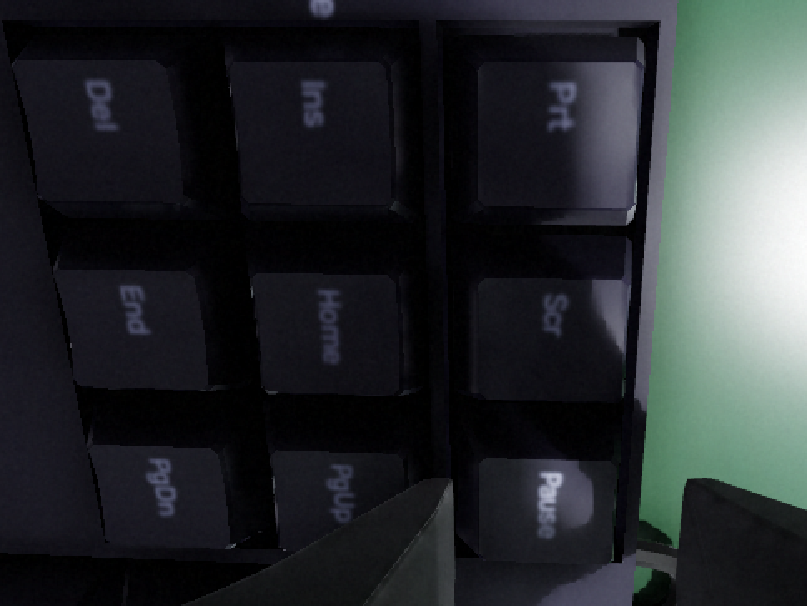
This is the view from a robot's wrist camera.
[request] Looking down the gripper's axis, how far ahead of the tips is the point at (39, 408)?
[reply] About 1 cm.
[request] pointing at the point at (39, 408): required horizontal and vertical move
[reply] Left by 6 cm, up by 1 cm.
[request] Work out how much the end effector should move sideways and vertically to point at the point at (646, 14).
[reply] Right by 1 cm, up by 5 cm.
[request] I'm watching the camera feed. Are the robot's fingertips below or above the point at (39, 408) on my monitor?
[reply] Below.
